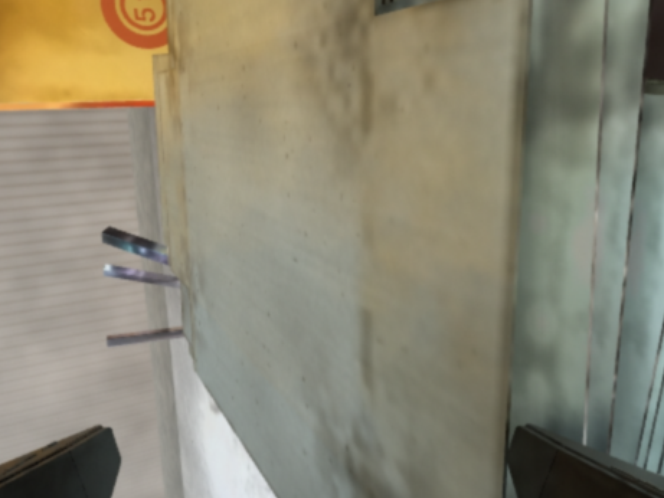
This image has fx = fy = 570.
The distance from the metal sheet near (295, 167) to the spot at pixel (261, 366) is 0.086 metres.
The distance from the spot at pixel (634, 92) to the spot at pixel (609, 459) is 0.057 metres.
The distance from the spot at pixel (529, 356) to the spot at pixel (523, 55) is 0.060 metres.
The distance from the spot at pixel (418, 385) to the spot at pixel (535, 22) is 0.077 metres.
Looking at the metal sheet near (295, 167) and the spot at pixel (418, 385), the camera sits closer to the spot at pixel (418, 385).
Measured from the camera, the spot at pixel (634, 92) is 0.090 metres away.
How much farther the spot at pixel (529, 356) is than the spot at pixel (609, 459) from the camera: 0.028 metres.
